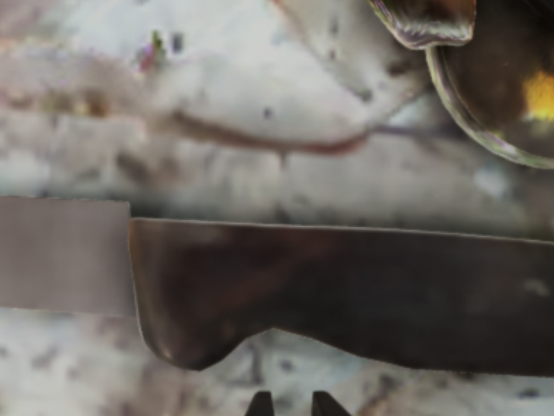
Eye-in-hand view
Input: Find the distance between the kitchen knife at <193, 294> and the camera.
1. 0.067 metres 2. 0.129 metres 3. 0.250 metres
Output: 2
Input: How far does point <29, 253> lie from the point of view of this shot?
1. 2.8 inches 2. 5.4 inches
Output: 2
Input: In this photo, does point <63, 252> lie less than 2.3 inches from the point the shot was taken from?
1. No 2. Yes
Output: 1
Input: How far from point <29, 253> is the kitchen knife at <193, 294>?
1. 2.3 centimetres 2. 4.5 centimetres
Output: 2
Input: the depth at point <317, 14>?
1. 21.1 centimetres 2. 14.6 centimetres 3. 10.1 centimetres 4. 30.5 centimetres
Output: 2
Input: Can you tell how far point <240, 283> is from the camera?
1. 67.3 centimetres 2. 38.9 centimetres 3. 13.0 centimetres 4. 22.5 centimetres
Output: 3
